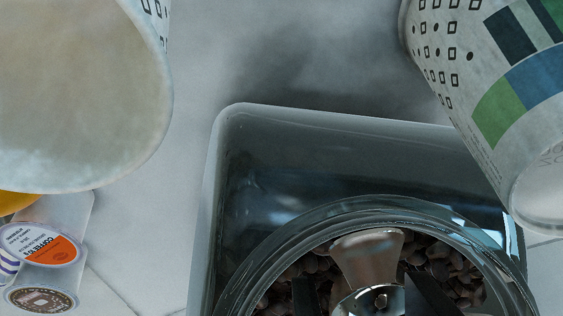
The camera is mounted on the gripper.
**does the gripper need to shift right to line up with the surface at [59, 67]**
No

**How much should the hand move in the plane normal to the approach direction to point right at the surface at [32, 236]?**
Move 17.0 cm left and 1.3 cm down.

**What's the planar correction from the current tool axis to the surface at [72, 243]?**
Go 14.8 cm left and 2.0 cm down.

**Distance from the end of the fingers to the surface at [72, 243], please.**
Estimated at 19.5 cm.

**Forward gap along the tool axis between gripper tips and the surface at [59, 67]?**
Around 3.4 cm forward.

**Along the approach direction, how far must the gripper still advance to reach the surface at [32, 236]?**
Close to 12.1 cm.

